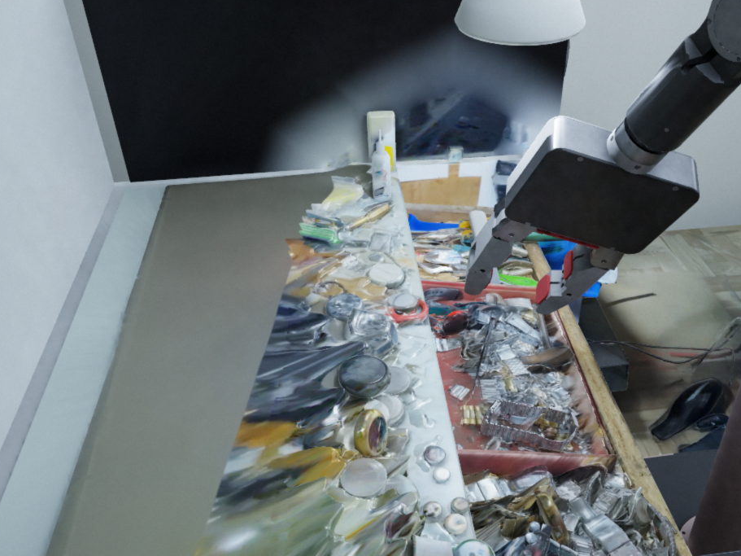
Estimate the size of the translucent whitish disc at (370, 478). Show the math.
Real size ~ 3.9 cm
Edges: (343, 472), (386, 483)
Size in the image = sqrt((386 - 343)**2 + (483 - 472)**2) = 44 px
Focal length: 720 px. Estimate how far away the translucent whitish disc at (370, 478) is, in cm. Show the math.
Depth = focal length * real size / size in the image = 720 * 3.9 / 44 = 63.8 cm
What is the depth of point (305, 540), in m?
0.560
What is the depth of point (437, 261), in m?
1.027
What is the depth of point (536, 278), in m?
1.046
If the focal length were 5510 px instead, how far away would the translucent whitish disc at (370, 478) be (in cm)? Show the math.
Depth = focal length * real size / size in the image = 5510 * 3.9 / 44 = 488.4 cm
